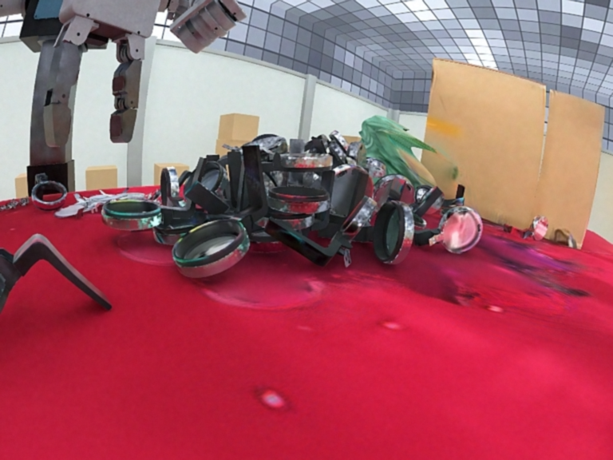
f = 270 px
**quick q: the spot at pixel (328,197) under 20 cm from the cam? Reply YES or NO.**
NO

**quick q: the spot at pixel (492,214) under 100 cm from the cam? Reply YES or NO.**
YES

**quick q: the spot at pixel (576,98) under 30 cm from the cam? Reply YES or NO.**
NO

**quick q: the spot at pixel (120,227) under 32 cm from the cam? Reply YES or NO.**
YES

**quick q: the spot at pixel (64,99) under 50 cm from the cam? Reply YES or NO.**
YES

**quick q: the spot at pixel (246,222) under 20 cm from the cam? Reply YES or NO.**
NO

